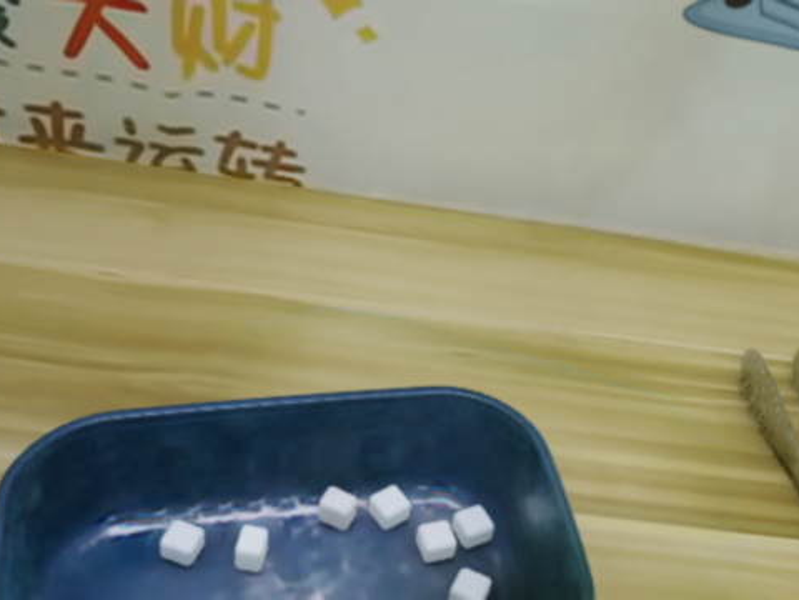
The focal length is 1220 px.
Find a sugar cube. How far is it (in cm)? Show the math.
Pixel: (253, 544)
Opposite edges: (246, 569), (256, 526)
Apparent size = sqrt((256 - 246)**2 + (569 - 526)**2) = 44 px
Real size ~ 2.0 cm
Distance = focal length * real size / apparent size = 1220 * 2.0 / 44 = 55.5 cm
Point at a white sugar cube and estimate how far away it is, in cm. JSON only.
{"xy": [343, 514], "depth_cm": 58.9}
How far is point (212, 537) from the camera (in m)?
0.584
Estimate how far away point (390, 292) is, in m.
0.738
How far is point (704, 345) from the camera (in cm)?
75.0
